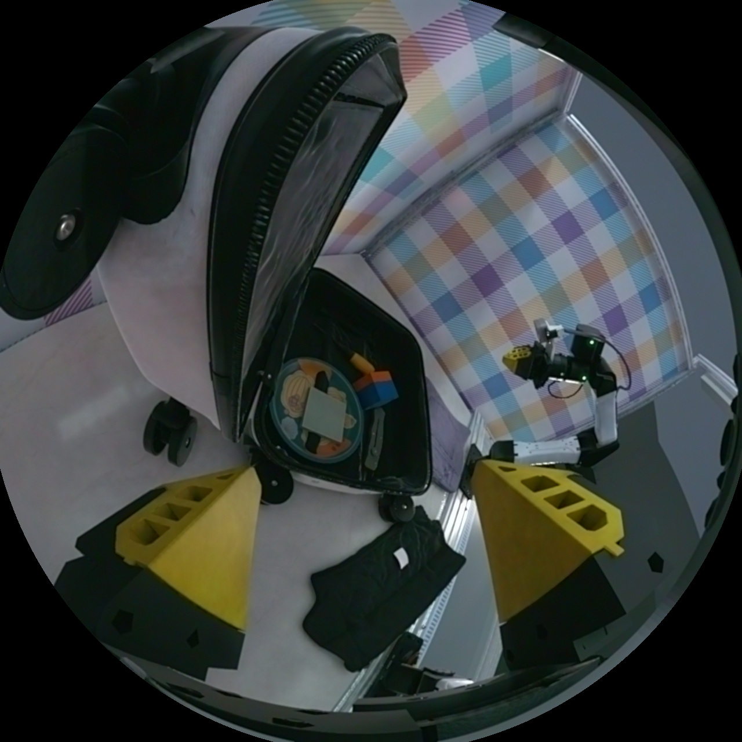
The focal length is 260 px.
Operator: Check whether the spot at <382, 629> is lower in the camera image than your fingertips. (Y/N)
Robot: Y.
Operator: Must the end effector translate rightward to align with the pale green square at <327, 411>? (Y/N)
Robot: N
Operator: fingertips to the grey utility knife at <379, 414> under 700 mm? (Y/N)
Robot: Y
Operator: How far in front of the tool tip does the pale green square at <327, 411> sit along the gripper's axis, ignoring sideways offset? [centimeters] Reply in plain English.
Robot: Along the gripper's pointing direction, the pale green square at <327, 411> lies ahead of the fingertips by 29.7 cm.
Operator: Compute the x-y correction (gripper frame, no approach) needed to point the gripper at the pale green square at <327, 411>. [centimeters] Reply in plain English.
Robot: Aligning the claw with the pale green square at <327, 411> in the gripper frame takes 5.7 cm to the left and 16.6 cm down.
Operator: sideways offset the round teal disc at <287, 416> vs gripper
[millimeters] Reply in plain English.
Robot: The left/right gap between the gripper fingers and the round teal disc at <287, 416> measures 114 mm to the left.
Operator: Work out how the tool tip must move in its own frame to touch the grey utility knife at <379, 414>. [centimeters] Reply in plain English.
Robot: Using the gripper's own axes, the move from the fingertips to the grey utility knife at <379, 414> is 3.5 cm to the right, 22.2 cm down and 36.8 cm forward.
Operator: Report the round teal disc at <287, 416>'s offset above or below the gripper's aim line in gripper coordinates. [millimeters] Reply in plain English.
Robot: In the gripper frame, the vertical correction needed to align with the round teal disc at <287, 416> is 147 mm down.
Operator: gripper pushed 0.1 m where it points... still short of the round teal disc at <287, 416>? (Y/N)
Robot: Y
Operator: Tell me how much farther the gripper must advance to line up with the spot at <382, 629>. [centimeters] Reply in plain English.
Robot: The along-axis distance from the fingertips to the spot at <382, 629> works out to 0.9 cm.
